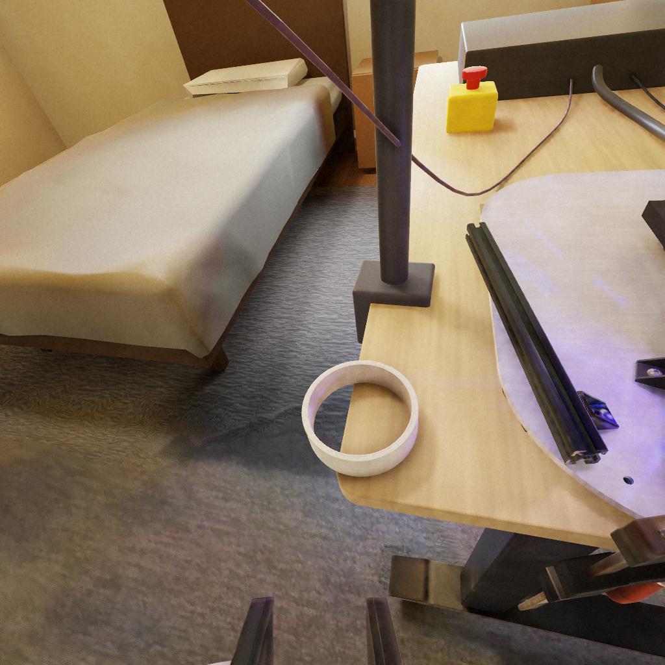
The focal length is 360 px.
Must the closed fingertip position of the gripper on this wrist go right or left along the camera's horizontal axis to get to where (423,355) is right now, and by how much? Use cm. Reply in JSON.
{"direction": "right", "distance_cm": 8.5}

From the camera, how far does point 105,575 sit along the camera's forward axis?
0.926 m

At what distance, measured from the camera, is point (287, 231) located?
199.3cm

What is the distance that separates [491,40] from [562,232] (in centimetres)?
59.3

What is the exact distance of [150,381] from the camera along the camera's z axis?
4.472 ft

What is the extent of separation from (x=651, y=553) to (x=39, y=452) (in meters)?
1.556

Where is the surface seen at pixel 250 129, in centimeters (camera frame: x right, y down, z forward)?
(-35.3, -87.3, 156.5)

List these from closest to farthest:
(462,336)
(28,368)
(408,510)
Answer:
(408,510)
(462,336)
(28,368)

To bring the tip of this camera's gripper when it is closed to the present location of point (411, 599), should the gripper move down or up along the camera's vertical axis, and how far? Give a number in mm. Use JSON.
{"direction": "down", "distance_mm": 448}

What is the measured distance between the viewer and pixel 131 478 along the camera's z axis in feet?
3.611

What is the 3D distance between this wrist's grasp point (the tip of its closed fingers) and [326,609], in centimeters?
86.6

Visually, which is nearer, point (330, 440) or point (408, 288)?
point (408, 288)

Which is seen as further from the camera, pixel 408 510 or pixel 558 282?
pixel 558 282

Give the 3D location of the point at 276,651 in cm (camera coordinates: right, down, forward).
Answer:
(-12.0, 68.3, 78.1)

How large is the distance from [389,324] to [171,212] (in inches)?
39.03

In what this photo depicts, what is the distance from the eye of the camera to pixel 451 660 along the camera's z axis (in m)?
0.735

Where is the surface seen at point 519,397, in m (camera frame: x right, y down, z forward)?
(0.141, 0.049, 0.275)

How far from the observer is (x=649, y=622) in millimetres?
675

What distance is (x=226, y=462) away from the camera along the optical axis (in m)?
1.097

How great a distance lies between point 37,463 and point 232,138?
139.4cm

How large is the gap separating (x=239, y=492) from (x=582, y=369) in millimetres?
972

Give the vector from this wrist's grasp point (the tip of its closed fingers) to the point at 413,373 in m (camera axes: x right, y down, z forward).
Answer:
(0.073, -0.069, 0.185)

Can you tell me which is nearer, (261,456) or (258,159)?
(261,456)

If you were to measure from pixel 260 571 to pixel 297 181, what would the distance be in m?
1.456

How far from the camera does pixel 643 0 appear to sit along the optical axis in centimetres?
81.5

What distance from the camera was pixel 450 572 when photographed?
2.520 feet

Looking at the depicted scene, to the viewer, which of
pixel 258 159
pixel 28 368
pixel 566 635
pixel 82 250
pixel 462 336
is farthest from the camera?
pixel 28 368
